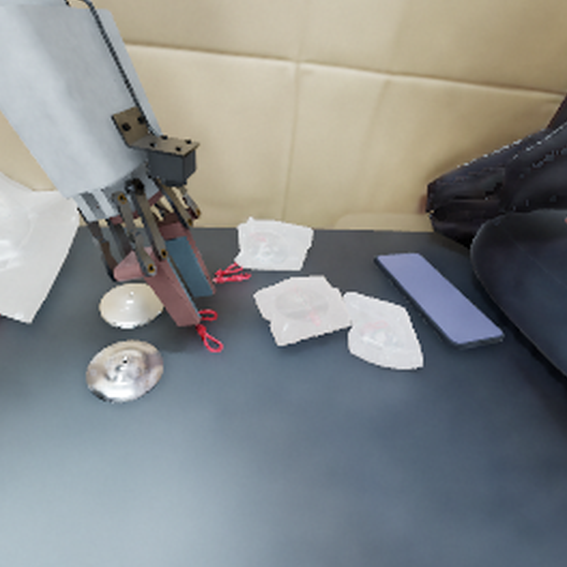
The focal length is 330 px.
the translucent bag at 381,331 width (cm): 5.6
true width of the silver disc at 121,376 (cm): 5.2
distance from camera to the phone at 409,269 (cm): 39.2
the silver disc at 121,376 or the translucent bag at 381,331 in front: silver disc
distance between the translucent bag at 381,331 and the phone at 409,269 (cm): 14.5
